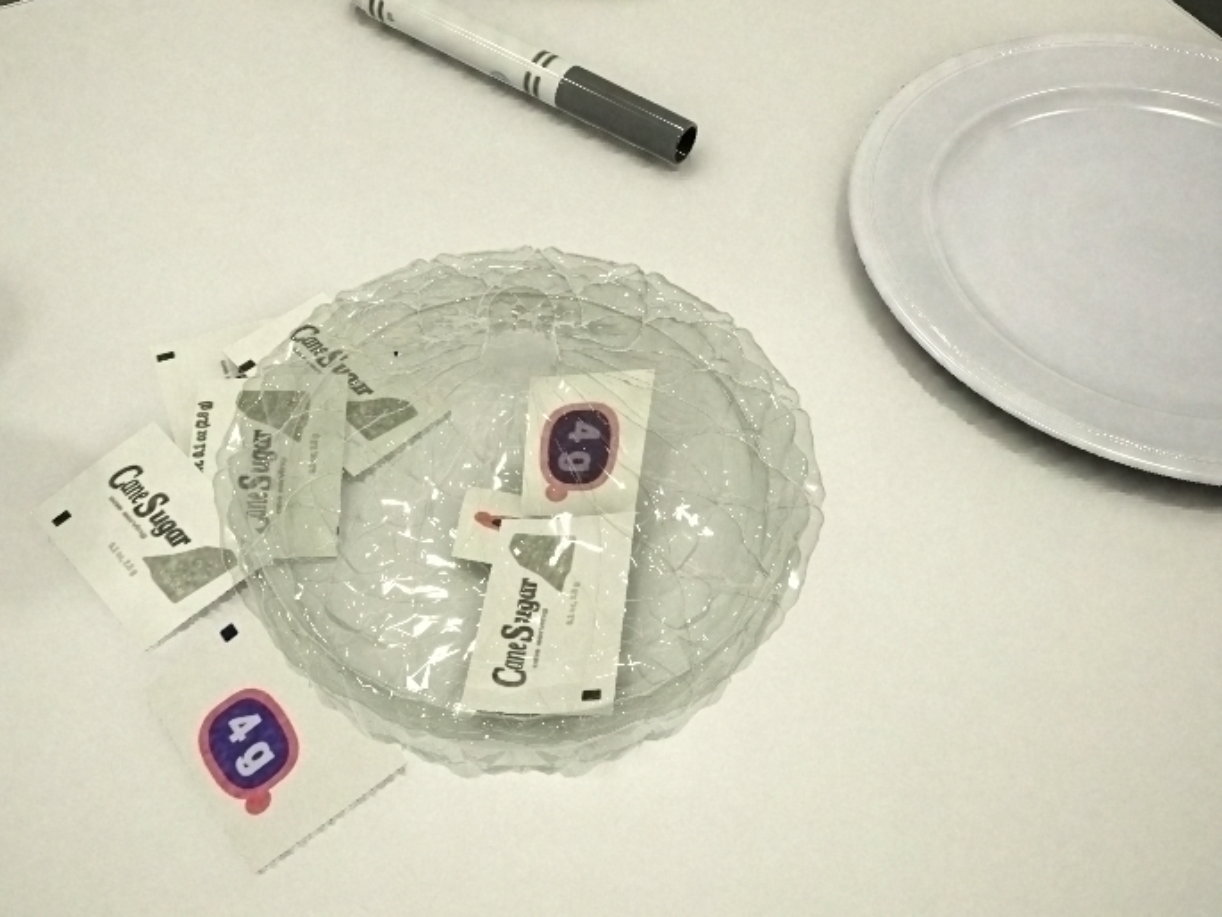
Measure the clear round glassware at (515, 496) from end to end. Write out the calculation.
Actual span ≈ 12.5 cm
Edges: (219, 524), (818, 468)
Span in pixels = sqrt((818 - 219)^2 + (524 - 468)^2) = 602 px
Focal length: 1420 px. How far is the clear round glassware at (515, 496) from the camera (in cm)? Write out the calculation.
Distance = focal length * actual span / span in pixels = 1420 * 12.5 / 602 = 29.5 cm
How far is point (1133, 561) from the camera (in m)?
0.359
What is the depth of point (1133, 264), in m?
0.424
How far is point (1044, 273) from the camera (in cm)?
42.1
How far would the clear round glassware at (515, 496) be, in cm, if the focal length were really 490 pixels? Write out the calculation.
Distance = focal length * actual span / span in pixels = 490 * 12.5 / 602 = 10.2 cm
